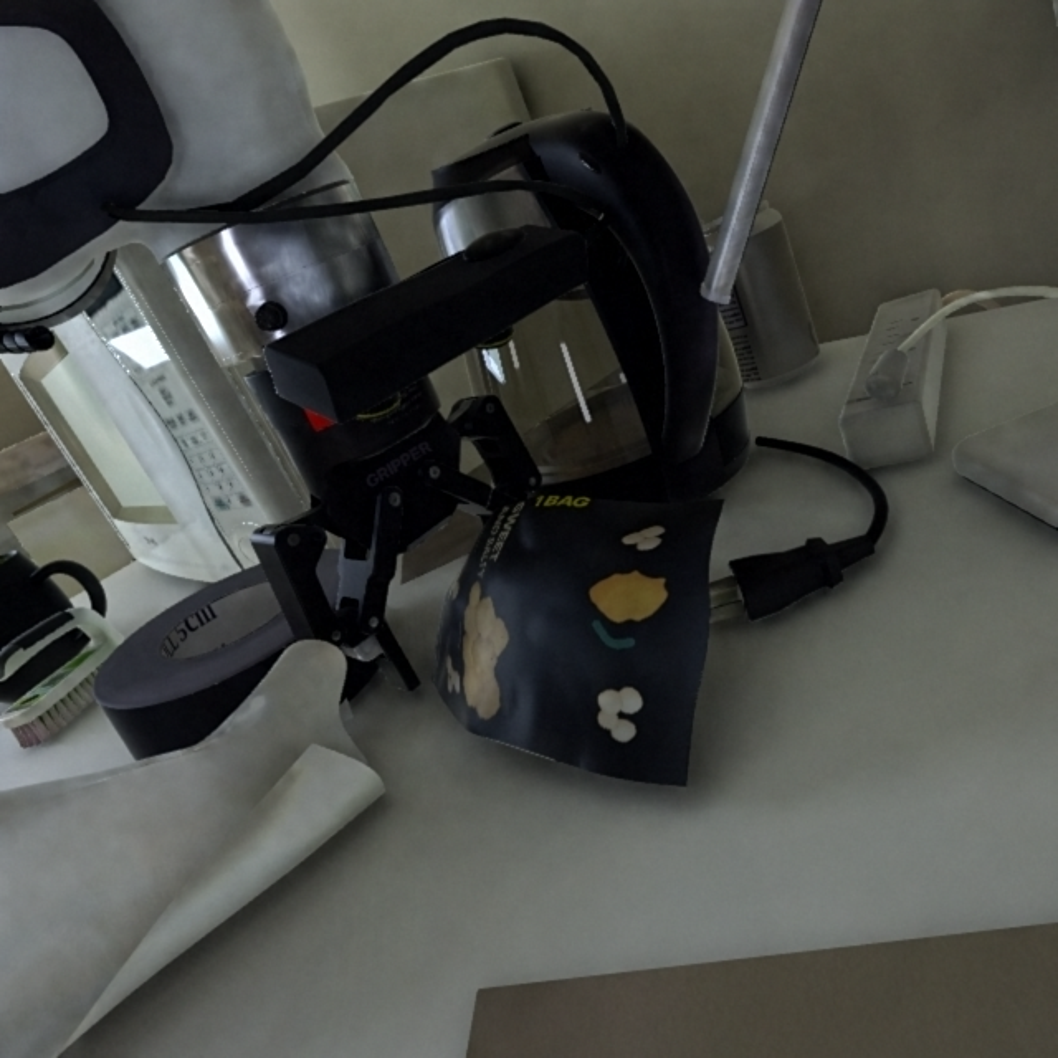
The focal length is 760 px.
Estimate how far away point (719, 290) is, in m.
0.272
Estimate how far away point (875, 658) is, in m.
0.259
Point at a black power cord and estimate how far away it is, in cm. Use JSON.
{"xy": [819, 559], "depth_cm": 30.0}
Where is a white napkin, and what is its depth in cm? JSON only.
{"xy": [73, 910], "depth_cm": 28.0}
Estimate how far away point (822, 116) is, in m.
0.536
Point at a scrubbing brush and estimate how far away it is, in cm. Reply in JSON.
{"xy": [50, 705], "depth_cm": 53.3}
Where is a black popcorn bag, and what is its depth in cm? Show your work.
Location: (534, 642)
Opposite edges: (557, 761), (590, 497)
Span in the image = √((590 - 557)² + (761 - 497)²) = 266 px
True span ≈ 9.8 cm
Distance = focal length · true span / span in the image = 760 · 9.8 / 266 = 28.0 cm
